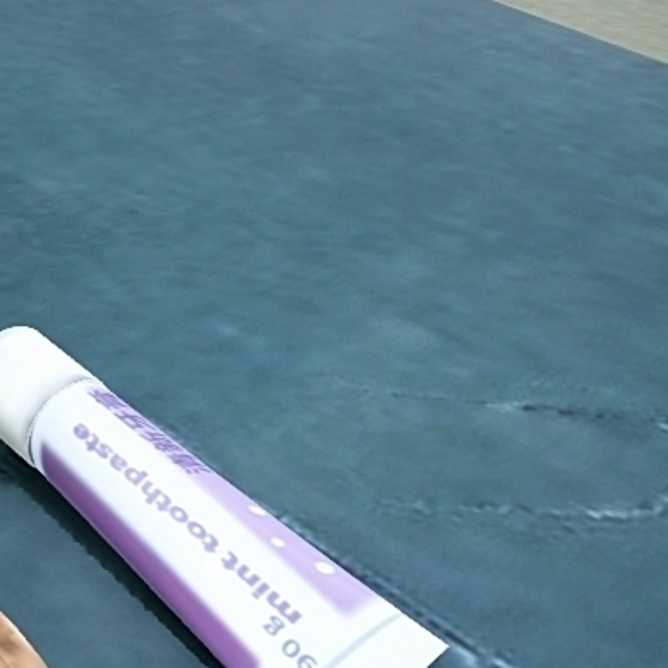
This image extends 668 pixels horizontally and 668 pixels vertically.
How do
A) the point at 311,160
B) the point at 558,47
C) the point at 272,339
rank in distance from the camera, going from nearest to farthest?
the point at 272,339, the point at 311,160, the point at 558,47

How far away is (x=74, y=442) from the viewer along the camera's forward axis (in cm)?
35.6

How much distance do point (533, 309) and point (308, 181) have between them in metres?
0.128

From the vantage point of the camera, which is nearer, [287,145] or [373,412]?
[373,412]

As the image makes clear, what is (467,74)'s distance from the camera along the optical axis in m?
0.681

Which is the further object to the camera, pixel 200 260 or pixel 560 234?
pixel 560 234

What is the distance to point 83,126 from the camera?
586 millimetres

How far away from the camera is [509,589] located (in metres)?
0.365

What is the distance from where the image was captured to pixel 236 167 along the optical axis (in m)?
0.566

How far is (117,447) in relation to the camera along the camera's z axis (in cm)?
35.5

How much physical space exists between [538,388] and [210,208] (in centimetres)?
16.7

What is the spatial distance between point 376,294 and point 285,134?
0.462ft

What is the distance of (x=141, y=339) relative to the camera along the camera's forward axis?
44.9cm

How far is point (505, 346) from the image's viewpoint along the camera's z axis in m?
0.469

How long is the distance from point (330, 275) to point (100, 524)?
180mm

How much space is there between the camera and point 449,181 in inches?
22.65

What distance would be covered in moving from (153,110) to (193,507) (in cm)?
30.9

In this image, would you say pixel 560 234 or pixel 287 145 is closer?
pixel 560 234

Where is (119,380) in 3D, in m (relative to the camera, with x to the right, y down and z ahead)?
(-0.074, 0.016, 0.428)

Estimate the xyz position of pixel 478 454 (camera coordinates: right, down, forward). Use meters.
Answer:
(0.047, 0.040, 0.415)

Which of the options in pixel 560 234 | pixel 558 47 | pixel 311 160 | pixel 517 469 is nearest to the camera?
pixel 517 469

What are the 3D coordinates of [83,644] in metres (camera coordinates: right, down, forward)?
(-0.067, 0.083, 0.331)

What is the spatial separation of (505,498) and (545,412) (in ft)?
0.165
